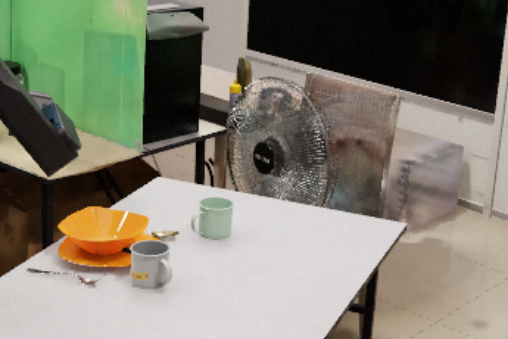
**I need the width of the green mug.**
10 centimeters

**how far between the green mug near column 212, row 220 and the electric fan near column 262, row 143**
69 centimeters

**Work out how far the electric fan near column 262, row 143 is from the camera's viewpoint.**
319 centimeters

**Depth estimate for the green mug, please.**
253 centimeters

